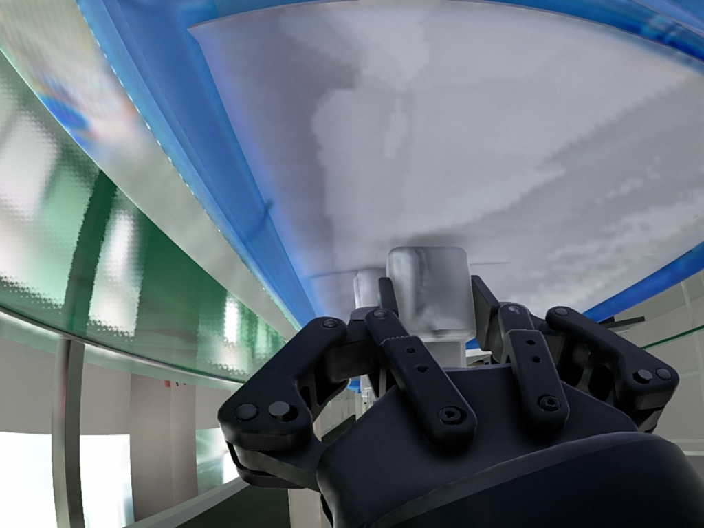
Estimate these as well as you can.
How far back from the lens is point 547,150? (in cm) Digits only.
10.6
What depth would a depth sensor at the camera report for point 342,199? (in cm) Digits only.
13.2
what is distance of point 236,208 to the camera
(in cm) Digits only.
10.2
